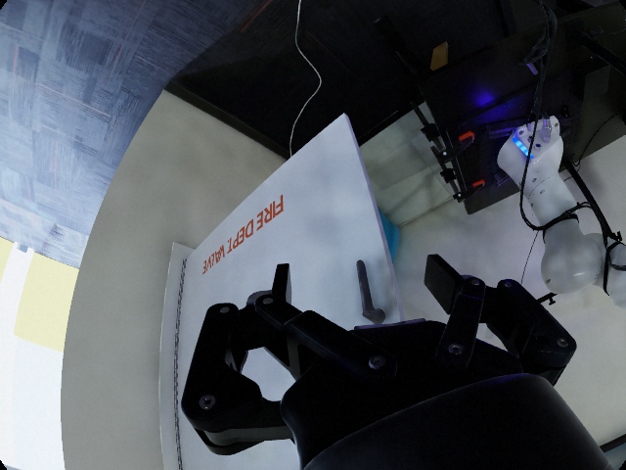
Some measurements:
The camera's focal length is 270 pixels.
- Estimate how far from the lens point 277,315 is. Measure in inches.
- About 3.9 in from the camera.
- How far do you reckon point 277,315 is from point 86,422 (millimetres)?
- It comes to 717 mm.
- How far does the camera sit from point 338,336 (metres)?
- It's roughly 0.081 m from the lens.
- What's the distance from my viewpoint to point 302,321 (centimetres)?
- Its depth is about 9.0 cm.
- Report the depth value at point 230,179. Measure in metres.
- Around 1.104 m.
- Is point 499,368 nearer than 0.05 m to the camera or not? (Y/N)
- N
